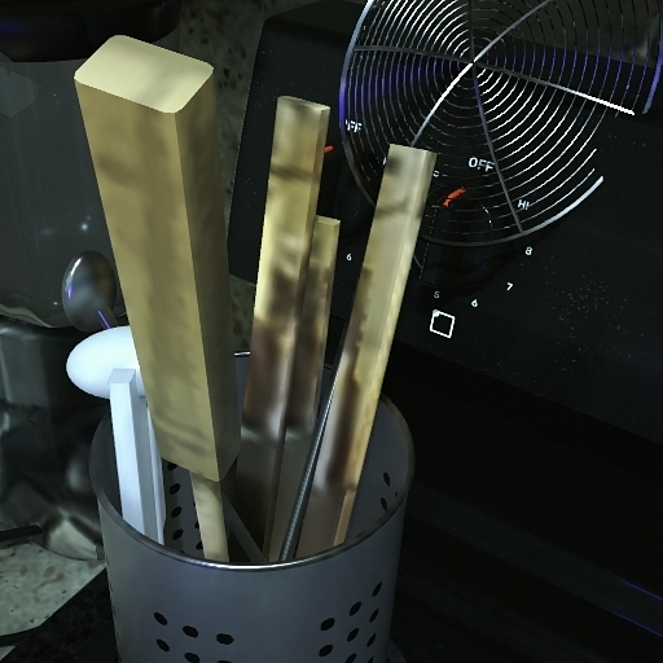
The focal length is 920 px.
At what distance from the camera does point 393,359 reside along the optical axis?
542 mm

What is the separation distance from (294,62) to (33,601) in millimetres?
368

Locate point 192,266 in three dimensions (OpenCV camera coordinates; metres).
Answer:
(-0.027, -0.013, 0.177)

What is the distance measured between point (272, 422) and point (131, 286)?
208 mm

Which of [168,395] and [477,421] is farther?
[477,421]

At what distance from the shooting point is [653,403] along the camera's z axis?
421mm

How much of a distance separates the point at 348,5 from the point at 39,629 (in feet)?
1.26

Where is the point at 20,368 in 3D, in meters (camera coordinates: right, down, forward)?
(-0.190, 0.023, 0.563)

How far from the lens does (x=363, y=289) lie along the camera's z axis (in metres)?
0.37

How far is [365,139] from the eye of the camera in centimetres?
46.5

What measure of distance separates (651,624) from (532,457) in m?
0.11

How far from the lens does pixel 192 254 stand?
0.572ft

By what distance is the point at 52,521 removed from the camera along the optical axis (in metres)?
0.60

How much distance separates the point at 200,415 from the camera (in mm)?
222

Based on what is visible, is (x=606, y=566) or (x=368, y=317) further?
(x=606, y=566)

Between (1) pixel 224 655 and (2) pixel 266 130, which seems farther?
(2) pixel 266 130

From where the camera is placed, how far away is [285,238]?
1.177 ft
